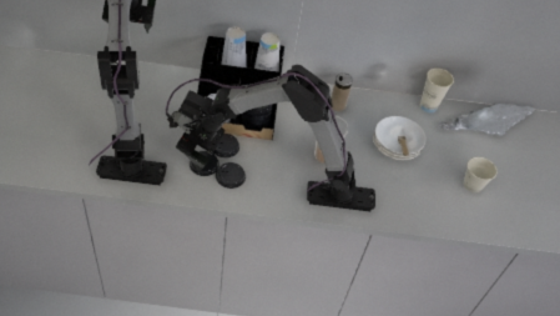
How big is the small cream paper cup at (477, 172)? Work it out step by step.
Actual size ~ 10.8 cm
Edges: (464, 186), (490, 160)
Size in the image = sqrt((490 - 464)**2 + (186 - 160)**2) = 37 px
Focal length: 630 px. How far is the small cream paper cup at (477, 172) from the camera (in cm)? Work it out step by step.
Distance = focal length * actual size / size in the image = 630 * 10.8 / 37 = 183.9 cm
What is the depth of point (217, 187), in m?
1.868
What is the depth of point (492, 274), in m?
2.090
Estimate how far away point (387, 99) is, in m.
2.147
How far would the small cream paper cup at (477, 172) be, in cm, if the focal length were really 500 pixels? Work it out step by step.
Distance = focal length * actual size / size in the image = 500 * 10.8 / 37 = 145.9 cm
